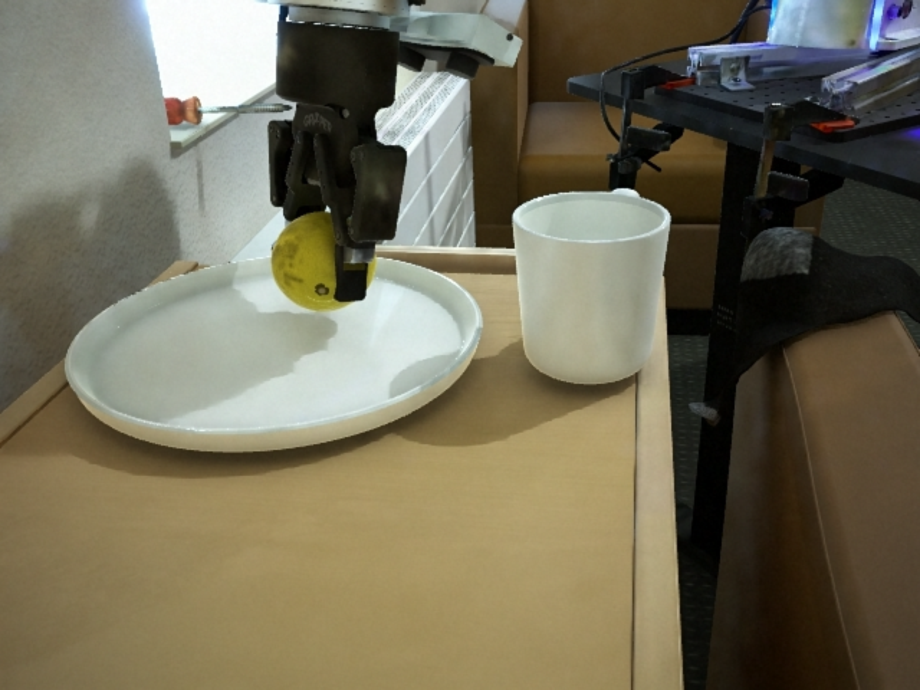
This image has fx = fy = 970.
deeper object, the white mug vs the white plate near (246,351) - The white plate.
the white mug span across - 8.3 cm.
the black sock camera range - 72.9 cm.
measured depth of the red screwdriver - 102.9 cm.
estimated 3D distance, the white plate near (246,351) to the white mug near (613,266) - 24.8 cm.
